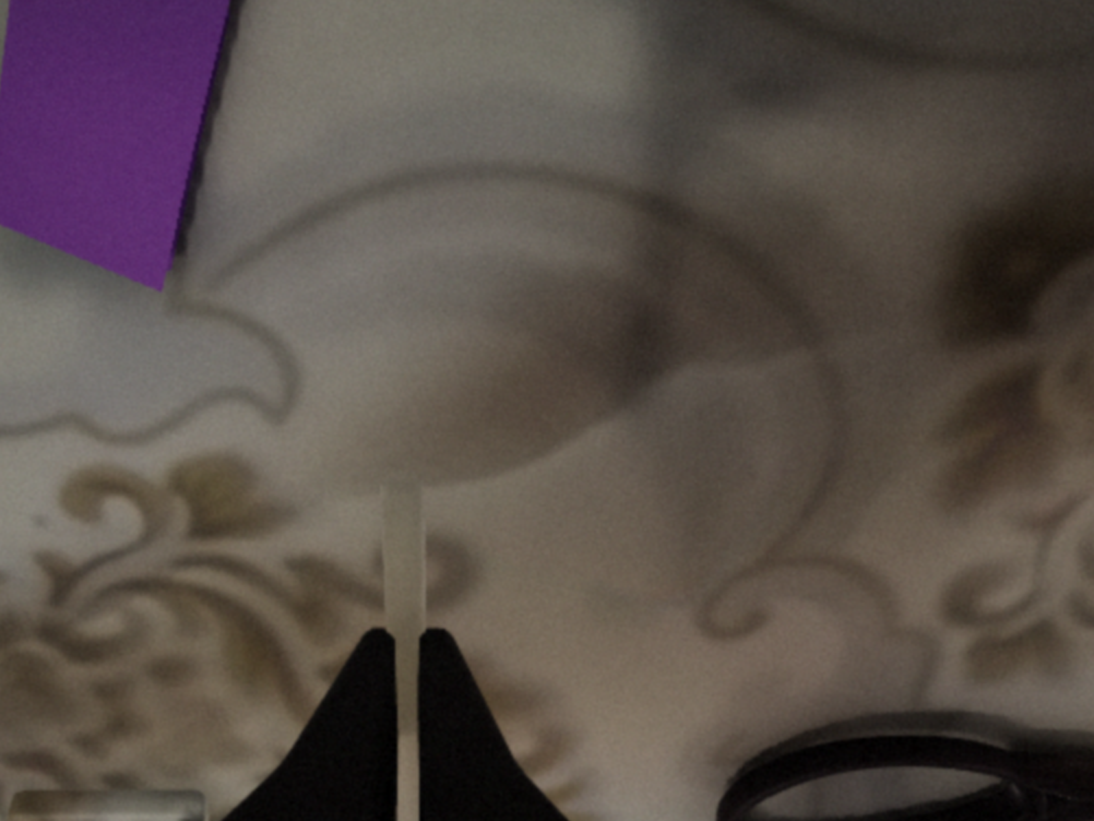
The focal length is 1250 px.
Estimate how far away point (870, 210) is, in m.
0.175
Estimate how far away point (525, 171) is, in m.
0.171
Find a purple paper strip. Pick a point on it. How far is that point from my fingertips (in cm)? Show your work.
Where the fingertips would meet: at (408, 671), depth ≈ 14.0 cm
Purple paper strip: at (92, 112), depth ≈ 16.1 cm
Forward = object depth - fingertip depth = 16.1 - 14.0 = 2.1 cm
Right of the fingertips ≈ -4.1 cm
Down from the fingertips ≈ -7.1 cm
Straight-line distance = sqrt(forward^2 + right^2 + down^2) = sqrt(2.1^2 + (-4.1)^2 + (-7.1)^2) = 8.5 cm
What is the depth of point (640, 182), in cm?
17.2
